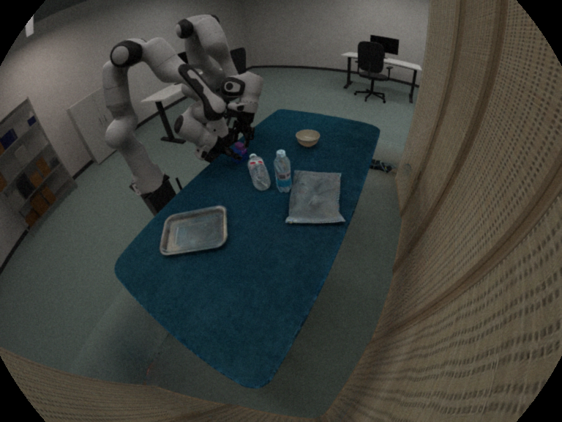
Question: What's the distance to the large clear bottle near [263, 178] from the camera position? Use a full sentence.
Answer: The camera sees the large clear bottle near [263, 178] at a depth of 80.1 centimetres.

Question: checking depth order, the small clear water bottle near [286, 183] or the cream bowl near [306, 135] nearer the camera? Use a full sentence.
Answer: In the comparison between the small clear water bottle near [286, 183] and the cream bowl near [306, 135], the closer to the camera is the small clear water bottle.

Question: distance from the point at [235, 121] to the large clear bottle near [263, 178]? Use a full sentence.
Answer: The large clear bottle near [263, 178] lies at a distance from the point at [235, 121] of about 36.2 centimetres.

Question: From this vantage point, how far off is the grey bag near [306, 193]? Use a full sentence.
Answer: From the viewpoint of this photo, the grey bag near [306, 193] is 77.7 centimetres away.

Question: Depth to the silver metal tray near [181, 228], please. Use a full sentence.
Answer: Relative to the camera, the silver metal tray near [181, 228] sits at a depth of 74.8 centimetres.

Question: How much distance separates the camera from the point at [201, 67]? Use a full sentence.
Answer: The point at [201, 67] is at a depth of 88.2 centimetres.

Question: Between the cream bowl near [306, 135] and the silver metal tray near [181, 228], how far is it? Use a full sentence.
Answer: Between the silver metal tray near [181, 228] and the cream bowl near [306, 135], the distance is 75.2 centimetres.

Question: Depth to the point at [216, 42], please. Use a full sentence.
Answer: The camera's distance to the point at [216, 42] comes out to 68.5 centimetres.

